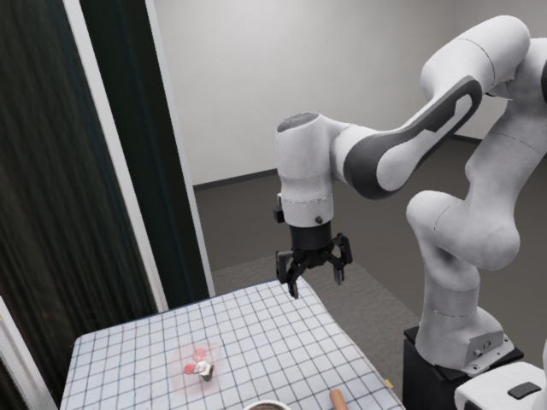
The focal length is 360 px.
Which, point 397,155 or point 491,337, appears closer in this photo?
point 397,155

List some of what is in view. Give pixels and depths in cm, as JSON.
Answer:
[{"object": "wooden stick", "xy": [335, 396], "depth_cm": 77.1}, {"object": "transparent pinkish square", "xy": [202, 362], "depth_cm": 83.0}]

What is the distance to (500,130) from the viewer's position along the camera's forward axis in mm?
709

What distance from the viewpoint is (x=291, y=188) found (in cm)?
58.8

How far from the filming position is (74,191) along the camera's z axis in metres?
1.063

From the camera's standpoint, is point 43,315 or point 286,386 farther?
point 43,315

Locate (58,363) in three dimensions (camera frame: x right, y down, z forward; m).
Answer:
(-0.649, 0.479, 1.085)

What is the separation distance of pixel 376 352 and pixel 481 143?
136.8 centimetres

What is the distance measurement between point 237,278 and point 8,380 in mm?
1649

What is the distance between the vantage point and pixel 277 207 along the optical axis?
2.280 feet

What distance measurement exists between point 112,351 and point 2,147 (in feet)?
2.012

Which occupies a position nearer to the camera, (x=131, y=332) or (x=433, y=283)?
(x=433, y=283)

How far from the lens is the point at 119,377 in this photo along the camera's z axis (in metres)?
0.926

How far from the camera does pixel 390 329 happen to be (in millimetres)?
1933

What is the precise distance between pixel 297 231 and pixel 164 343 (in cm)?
63.5

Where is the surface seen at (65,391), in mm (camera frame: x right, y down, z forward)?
(-523, 469, 903)

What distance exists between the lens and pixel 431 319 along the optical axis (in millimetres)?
826

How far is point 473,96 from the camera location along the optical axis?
21.72 inches
